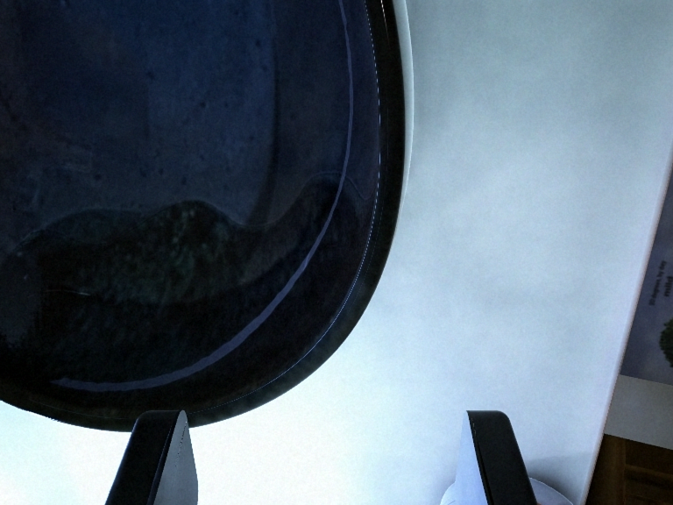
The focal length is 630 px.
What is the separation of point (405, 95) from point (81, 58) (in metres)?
0.122

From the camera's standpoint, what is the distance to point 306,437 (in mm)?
245

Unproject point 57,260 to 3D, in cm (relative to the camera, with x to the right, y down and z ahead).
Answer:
(-8.8, 0.3, 20.0)

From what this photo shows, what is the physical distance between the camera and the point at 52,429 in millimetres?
316

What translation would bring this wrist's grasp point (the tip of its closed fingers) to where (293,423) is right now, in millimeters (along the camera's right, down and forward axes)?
(-15, 34, 137)

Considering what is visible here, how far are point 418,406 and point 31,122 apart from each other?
155 millimetres

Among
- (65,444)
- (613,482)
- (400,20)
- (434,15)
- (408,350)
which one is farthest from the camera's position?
(613,482)

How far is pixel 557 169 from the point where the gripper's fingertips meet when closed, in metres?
0.093

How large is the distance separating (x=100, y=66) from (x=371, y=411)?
0.144 metres

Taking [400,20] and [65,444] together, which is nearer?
[400,20]

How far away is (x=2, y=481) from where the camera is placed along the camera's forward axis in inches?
14.45

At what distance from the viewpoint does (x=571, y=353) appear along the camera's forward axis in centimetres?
18.2

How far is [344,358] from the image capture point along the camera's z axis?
0.711 ft

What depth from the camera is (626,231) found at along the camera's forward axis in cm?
15.8

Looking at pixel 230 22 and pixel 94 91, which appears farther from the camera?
pixel 94 91

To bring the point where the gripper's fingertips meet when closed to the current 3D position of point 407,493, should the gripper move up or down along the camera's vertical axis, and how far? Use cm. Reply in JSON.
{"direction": "down", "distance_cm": 6.0}

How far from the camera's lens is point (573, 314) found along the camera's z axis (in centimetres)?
17.5

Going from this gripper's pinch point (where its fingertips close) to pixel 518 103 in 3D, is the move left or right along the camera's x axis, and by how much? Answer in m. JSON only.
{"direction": "right", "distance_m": 0.046}

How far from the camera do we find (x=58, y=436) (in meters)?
0.317

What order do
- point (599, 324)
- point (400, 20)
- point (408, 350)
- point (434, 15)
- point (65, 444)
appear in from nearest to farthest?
1. point (400, 20)
2. point (434, 15)
3. point (599, 324)
4. point (408, 350)
5. point (65, 444)

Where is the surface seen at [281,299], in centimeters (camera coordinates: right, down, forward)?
(-1.4, 1.2, 16.4)

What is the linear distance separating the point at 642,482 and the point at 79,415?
2.391 ft

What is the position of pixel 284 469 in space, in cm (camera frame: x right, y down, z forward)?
(-2.2, 9.0, 26.1)

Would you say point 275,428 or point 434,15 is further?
point 275,428

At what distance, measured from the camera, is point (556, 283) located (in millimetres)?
173

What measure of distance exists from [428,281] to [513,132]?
0.053 meters

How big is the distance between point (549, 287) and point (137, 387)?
4.67 inches
